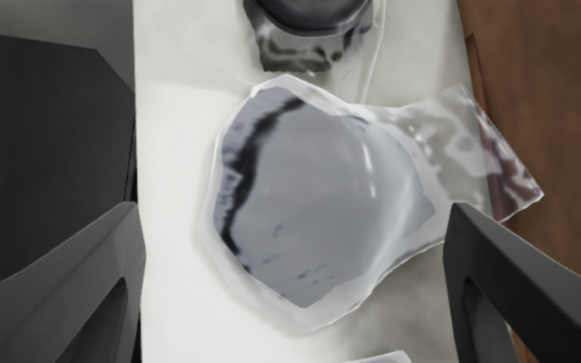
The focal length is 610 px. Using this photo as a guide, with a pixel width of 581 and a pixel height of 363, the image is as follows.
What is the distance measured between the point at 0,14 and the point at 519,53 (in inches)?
39.19

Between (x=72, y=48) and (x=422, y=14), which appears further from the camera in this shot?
(x=72, y=48)

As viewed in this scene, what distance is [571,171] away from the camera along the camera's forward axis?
0.27 meters

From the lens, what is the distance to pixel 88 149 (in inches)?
30.56

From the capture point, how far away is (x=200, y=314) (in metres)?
0.27

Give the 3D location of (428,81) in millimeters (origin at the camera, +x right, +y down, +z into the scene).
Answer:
(76, -55, 336)

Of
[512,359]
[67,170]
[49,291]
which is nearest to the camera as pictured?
[49,291]

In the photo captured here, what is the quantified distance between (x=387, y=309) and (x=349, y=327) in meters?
0.02

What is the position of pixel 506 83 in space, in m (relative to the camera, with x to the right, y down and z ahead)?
(0.111, -0.051, 0.316)

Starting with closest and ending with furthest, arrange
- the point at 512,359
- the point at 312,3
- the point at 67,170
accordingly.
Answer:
the point at 512,359 → the point at 312,3 → the point at 67,170

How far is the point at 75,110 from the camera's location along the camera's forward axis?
2.579ft

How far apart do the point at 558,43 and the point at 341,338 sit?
0.546 ft

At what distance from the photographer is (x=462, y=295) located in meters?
0.11

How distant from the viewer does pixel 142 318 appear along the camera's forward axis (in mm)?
266

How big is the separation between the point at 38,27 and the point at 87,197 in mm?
459

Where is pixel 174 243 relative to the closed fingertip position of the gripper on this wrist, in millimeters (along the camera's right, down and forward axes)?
(-53, 19, 158)

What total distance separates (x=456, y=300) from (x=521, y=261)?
2.9cm

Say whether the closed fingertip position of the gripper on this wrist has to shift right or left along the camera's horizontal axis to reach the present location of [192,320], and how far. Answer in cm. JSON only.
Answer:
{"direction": "left", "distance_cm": 4.4}

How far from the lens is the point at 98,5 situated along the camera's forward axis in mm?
1104

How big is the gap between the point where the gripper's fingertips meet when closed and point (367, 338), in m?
0.18

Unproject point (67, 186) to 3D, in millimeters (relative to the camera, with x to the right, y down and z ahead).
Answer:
(-275, 6, 757)

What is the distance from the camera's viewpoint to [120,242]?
0.10 metres

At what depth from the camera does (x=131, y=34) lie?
1.10m

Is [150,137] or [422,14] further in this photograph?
[422,14]

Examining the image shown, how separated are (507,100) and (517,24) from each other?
38 mm

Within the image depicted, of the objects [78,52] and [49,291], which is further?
[78,52]

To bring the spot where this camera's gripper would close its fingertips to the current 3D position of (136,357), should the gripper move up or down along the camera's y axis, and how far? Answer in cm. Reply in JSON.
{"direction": "down", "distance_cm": 26.5}
